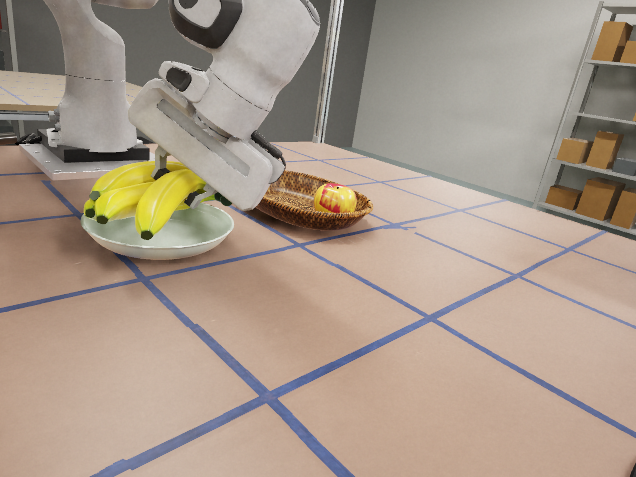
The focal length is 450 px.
<question>How far does the surface at (587, 330) lie from the point of view of this shot?
1. 0.564 m 2. 0.263 m 3. 1.209 m</question>
<answer>1</answer>
<question>Which one's nearer, the surface at (219, 403) or the surface at (245, 108)?
1. the surface at (245, 108) 2. the surface at (219, 403)</question>
<answer>2</answer>
<question>between the surface at (325, 150) and the surface at (78, 1) which is further from camera
1. the surface at (78, 1) 2. the surface at (325, 150)</question>
<answer>2</answer>
<question>Work out how far the surface at (72, 6) is from the camera's viewpoint.
1. 1.509 m 2. 2.817 m 3. 5.257 m 4. 0.809 m</question>
<answer>4</answer>
